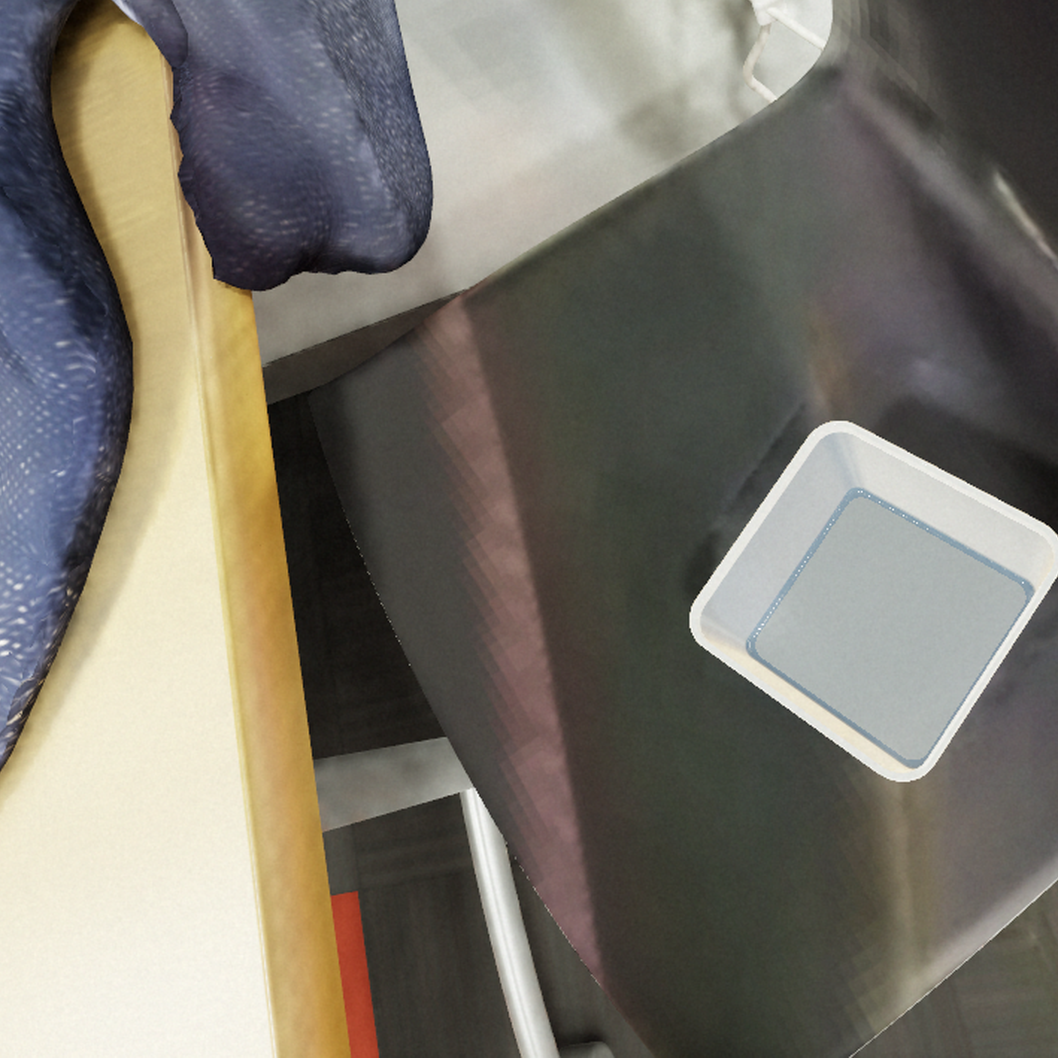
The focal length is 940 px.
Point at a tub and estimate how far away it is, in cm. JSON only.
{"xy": [922, 593], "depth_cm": 50.0}
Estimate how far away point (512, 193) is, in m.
0.87
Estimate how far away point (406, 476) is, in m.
0.58
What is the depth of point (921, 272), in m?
0.52
